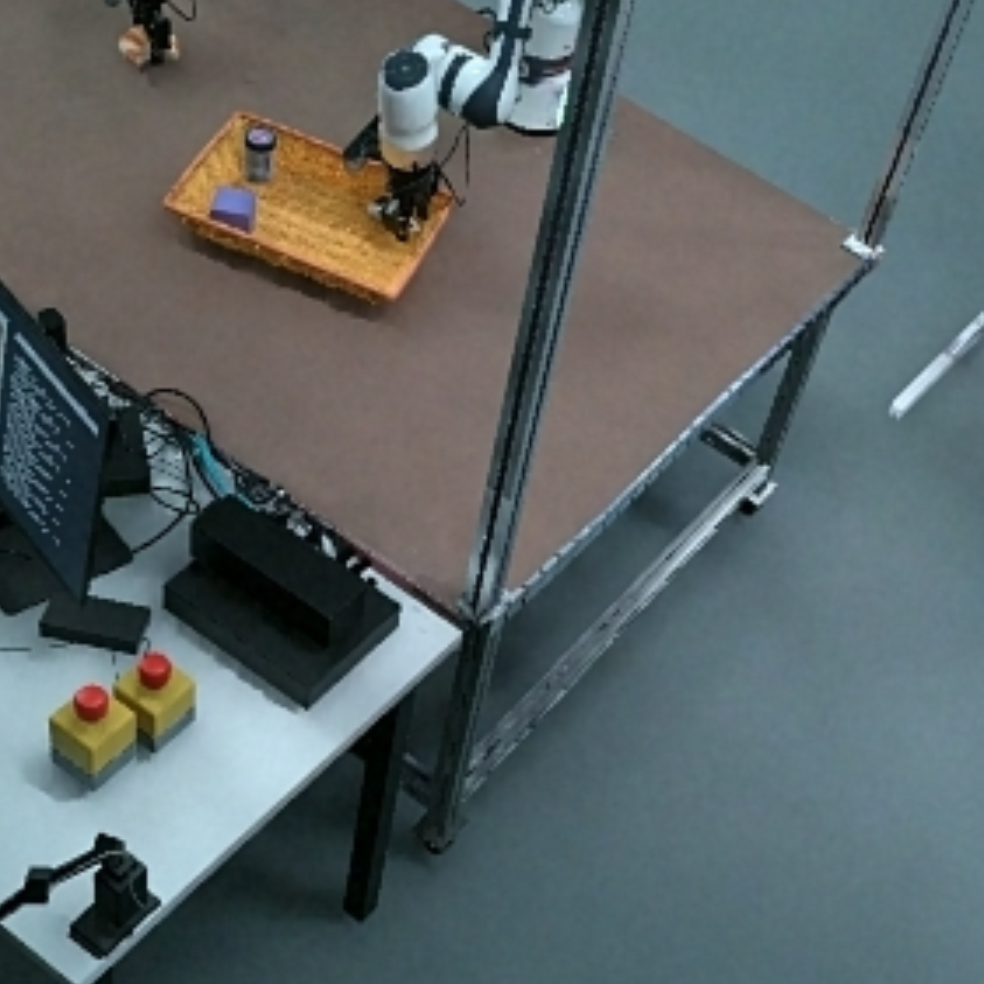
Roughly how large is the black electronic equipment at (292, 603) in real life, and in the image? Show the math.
Actual size ≈ 28.4 cm
Edge pixels: (189, 528), (367, 657)
Size in the image = √((367 - 189)² + (657 - 528)²) = 220 px
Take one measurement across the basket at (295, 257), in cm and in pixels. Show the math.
Actual size ≈ 39.9 cm
Edge pixels: (193, 163), (427, 254)
Size in the image = √((427 - 193)² + (254 - 163)²) = 251 px
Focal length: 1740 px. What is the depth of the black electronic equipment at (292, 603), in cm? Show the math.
Distance from the camera = focal length × actual size / size in the image = 1740 × 28.4 / 220 = 224.6 cm
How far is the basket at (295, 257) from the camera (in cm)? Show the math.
Distance from the camera = focal length × actual size / size in the image = 1740 × 39.9 / 251 = 276.6 cm
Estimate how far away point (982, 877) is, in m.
3.17
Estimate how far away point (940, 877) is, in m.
3.15
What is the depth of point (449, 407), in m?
2.63
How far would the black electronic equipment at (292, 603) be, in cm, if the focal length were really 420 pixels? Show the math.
Distance from the camera = focal length × actual size / size in the image = 420 × 28.4 / 220 = 54.2 cm
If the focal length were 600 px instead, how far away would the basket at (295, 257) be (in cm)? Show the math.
Distance from the camera = focal length × actual size / size in the image = 600 × 39.9 / 251 = 95.4 cm
